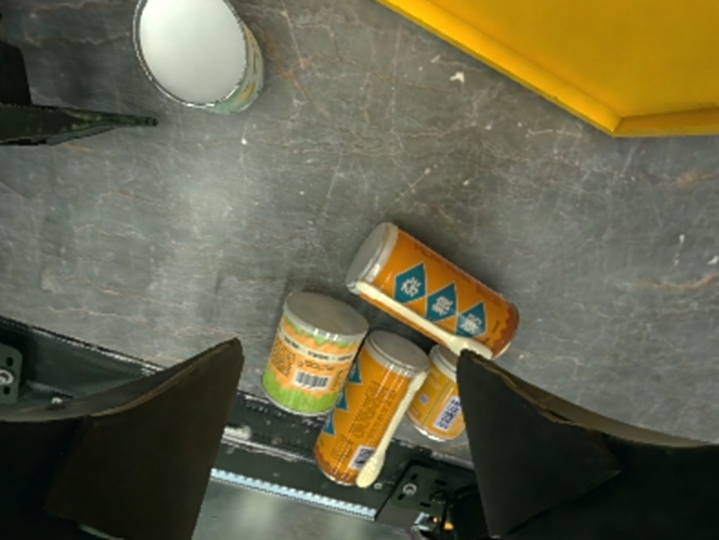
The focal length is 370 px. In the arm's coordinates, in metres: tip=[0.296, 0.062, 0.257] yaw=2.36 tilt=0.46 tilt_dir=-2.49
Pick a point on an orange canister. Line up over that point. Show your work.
Orange canister: at (479, 316)
Spot straight below the gripper: (340, 228)
Error right in the image ≈ 0.117 m
Error up in the image ≈ -0.057 m
Image right, in the arm's axes = (cos(yaw), sin(yaw)) = (cos(2.36), sin(2.36)) = (-0.710, 0.704)
Image up, in the arm's axes = (-sin(yaw), cos(yaw)) = (-0.704, -0.710)
Move = error right × image right + error up × image up = 0.117 × (-0.710, 0.704) + (-0.057) × (-0.704, -0.710) = (-0.043, 0.123) m
Goal = tip + move = (0.296, 0.062) + (-0.043, 0.123) = (0.253, 0.185) m
Distance to move = √((-0.043)² + 0.123²) = 0.130 m
Lined up already (within 0.02 m)? 0.130 ≥ 0.02, so no
